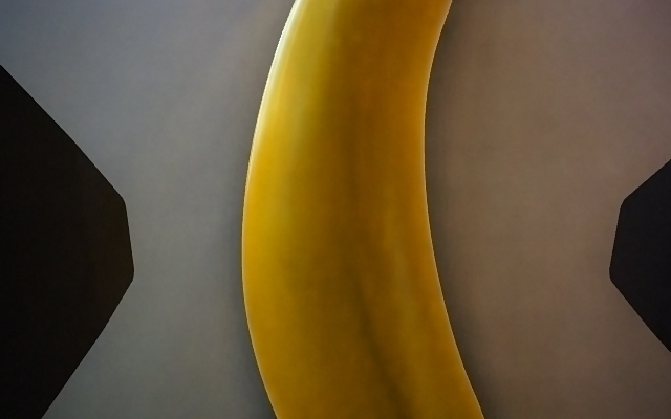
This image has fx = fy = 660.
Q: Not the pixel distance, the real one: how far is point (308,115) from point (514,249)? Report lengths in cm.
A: Just about 6.3 centimetres.
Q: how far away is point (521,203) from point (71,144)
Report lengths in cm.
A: Best guess: 11.5 centimetres.
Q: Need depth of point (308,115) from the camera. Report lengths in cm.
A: Point (308,115) sits about 12.2 centimetres away.
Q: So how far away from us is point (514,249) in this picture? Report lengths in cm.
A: Roughly 15.4 centimetres from the viewpoint.
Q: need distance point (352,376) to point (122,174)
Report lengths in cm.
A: I'd say 8.9 centimetres.
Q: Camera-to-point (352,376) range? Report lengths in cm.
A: Point (352,376) sits about 10.5 centimetres away.
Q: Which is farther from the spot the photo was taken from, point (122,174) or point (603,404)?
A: I think point (122,174).
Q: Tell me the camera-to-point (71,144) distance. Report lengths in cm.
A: Close to 7.0 centimetres.
